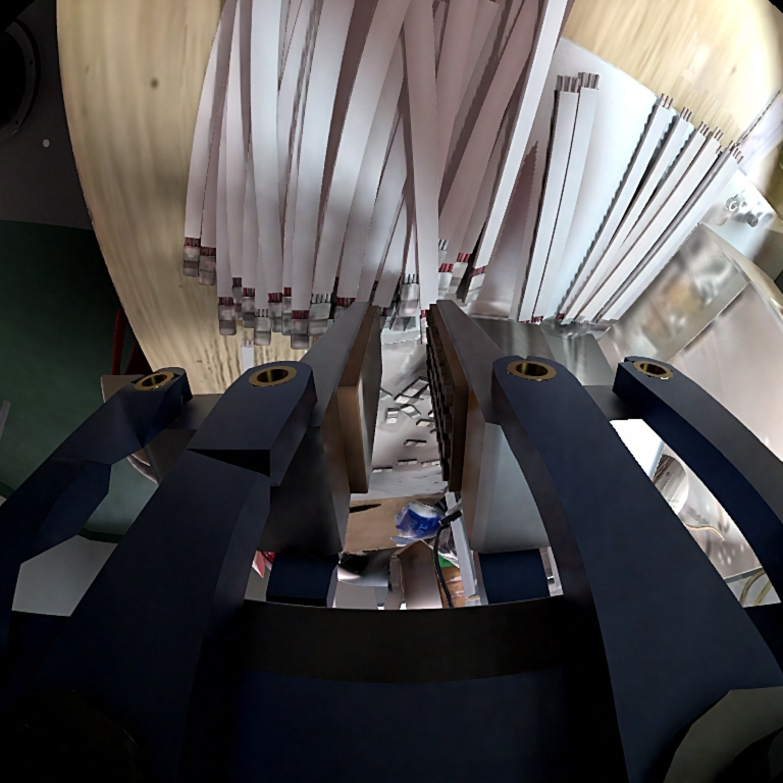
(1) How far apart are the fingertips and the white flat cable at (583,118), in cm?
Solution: 8.8cm
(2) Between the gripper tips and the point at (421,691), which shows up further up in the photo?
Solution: the gripper tips
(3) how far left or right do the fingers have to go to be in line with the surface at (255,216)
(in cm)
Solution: left 4.3cm
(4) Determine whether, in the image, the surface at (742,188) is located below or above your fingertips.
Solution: above
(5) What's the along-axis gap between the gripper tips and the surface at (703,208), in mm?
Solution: 31mm
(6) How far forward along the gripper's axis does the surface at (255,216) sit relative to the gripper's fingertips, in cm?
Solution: 0.9cm
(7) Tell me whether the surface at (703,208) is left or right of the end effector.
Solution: right
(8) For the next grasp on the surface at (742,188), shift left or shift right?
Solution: right
